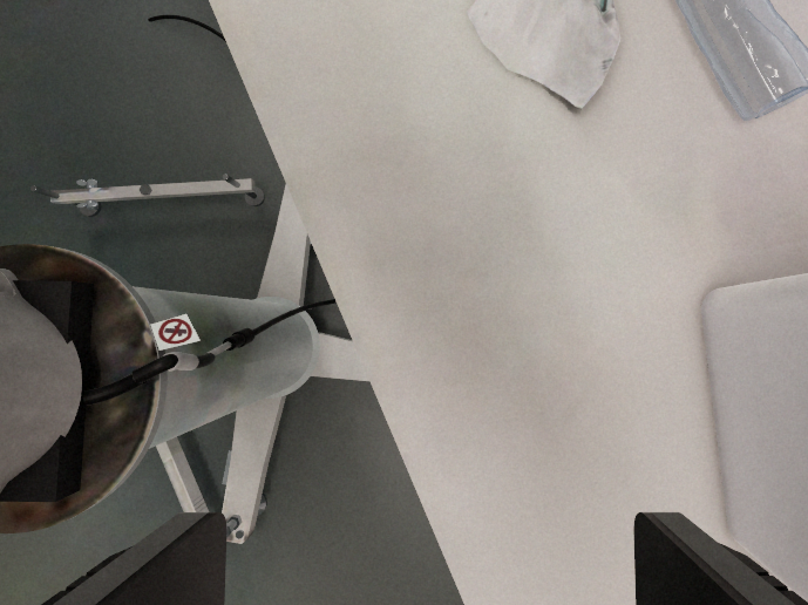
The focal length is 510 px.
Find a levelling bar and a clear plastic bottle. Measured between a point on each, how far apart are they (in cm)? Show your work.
Levelling bar: at (88, 198), depth ≈ 107.4 cm
Clear plastic bottle: at (742, 47), depth ≈ 39.5 cm
Difference across the image ≈ 97.6 cm
Depth difference = 107.4 − 39.5 = 67.9 cm
Distance = √(difference across the image² + depth difference²) = √(97.6² + 67.9²) = 118.9 cm
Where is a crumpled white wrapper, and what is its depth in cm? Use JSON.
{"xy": [554, 5], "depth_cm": 40.7}
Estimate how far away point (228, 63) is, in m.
1.213
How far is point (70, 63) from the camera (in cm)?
121.0
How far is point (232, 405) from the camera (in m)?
0.701
